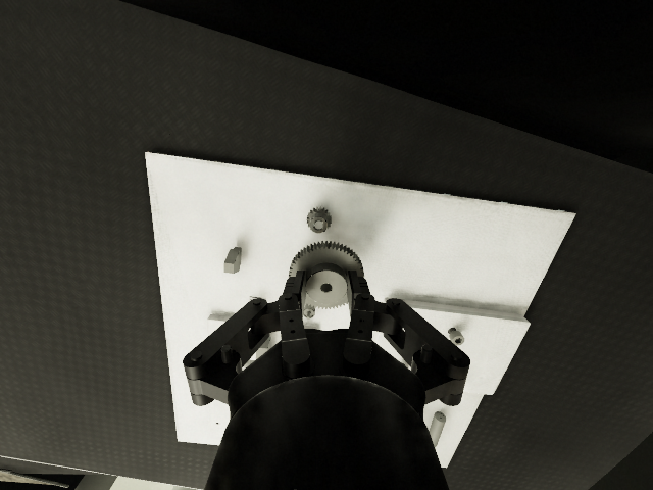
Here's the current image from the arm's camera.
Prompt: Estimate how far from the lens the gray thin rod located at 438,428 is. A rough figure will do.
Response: 0.34 meters

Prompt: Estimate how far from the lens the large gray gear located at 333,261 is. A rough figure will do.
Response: 0.22 meters

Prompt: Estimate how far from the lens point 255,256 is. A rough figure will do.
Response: 0.27 meters

